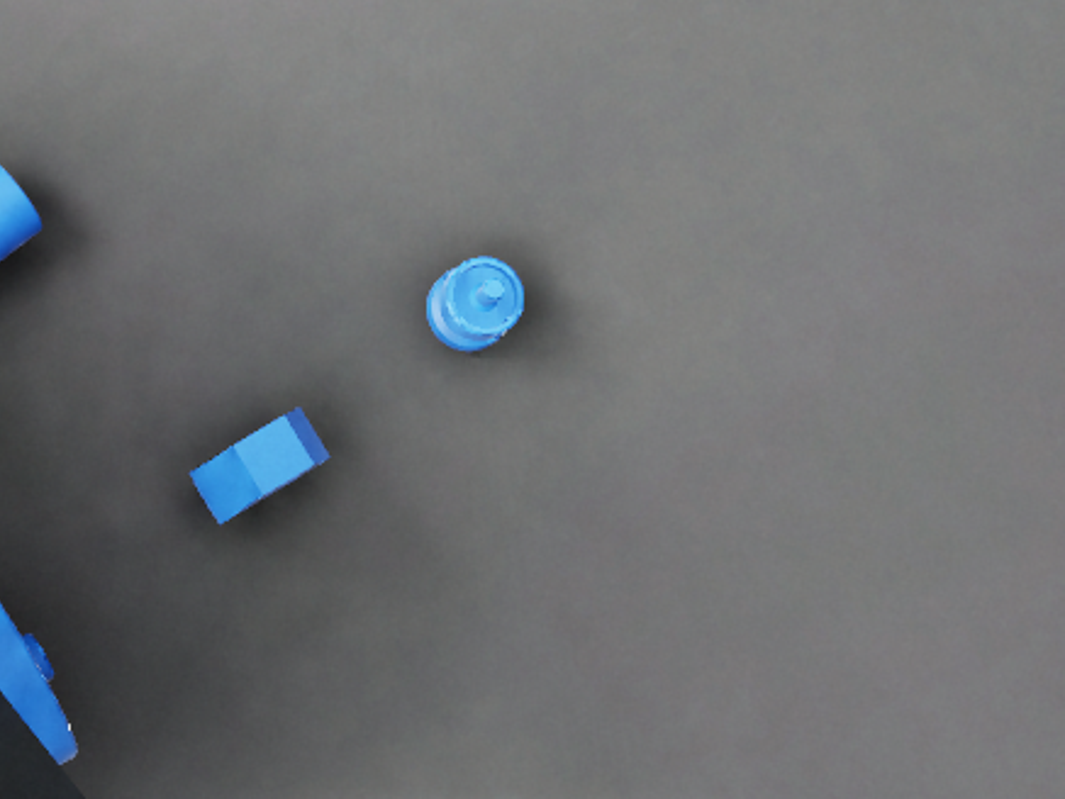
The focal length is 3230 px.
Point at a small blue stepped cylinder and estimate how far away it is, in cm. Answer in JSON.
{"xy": [471, 315], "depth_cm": 53.8}
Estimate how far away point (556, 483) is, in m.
0.549
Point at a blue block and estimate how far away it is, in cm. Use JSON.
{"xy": [291, 434], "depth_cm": 51.7}
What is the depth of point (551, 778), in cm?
54.1
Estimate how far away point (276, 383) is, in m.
0.545
